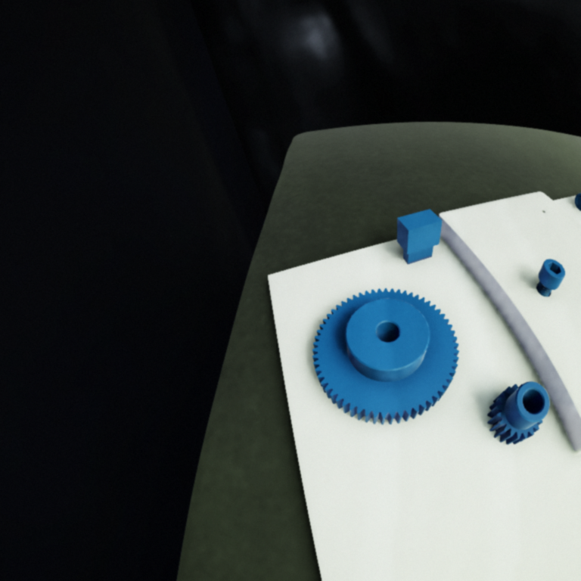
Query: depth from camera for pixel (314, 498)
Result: 86 mm
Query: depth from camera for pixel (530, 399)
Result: 74 mm
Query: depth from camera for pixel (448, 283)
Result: 135 mm
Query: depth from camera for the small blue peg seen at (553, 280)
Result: 88 mm
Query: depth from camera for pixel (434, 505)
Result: 72 mm
